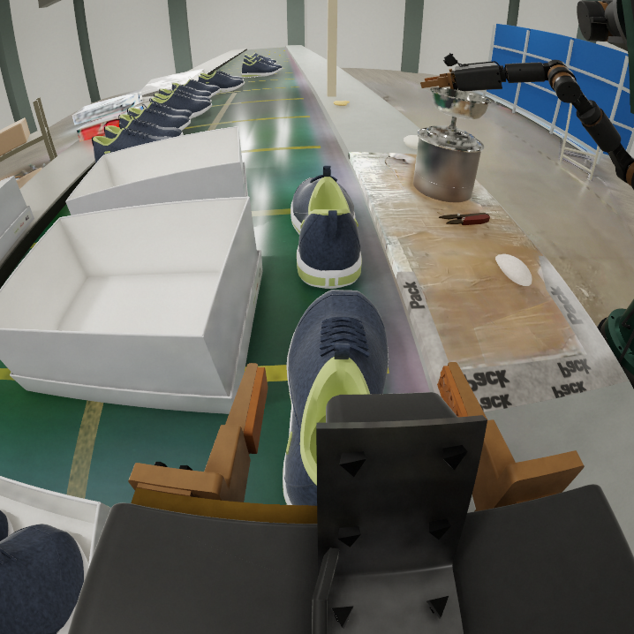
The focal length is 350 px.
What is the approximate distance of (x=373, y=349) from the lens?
29.3cm

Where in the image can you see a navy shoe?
(322, 253)

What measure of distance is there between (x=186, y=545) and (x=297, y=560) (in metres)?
0.025

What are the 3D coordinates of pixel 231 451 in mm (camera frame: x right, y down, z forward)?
(-26, 41, 98)

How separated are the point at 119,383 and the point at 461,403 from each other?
32.3cm

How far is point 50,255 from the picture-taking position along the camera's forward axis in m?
0.395

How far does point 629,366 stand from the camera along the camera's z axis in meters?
0.327

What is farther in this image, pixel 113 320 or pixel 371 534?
pixel 113 320

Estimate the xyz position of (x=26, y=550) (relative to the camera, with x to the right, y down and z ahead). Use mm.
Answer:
(-233, 186, 164)

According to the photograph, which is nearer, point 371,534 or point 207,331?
point 371,534

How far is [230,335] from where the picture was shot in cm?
33.4

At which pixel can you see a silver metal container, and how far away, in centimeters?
(448, 157), 52.6 centimeters

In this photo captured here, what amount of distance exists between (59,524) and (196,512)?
1.060ft

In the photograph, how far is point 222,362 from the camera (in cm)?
30.5

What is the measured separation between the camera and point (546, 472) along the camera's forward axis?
0.251 ft

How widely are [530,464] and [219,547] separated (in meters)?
0.084

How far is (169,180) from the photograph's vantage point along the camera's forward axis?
481 millimetres

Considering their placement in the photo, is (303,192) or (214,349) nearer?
(214,349)

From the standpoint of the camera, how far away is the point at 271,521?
0.073 m
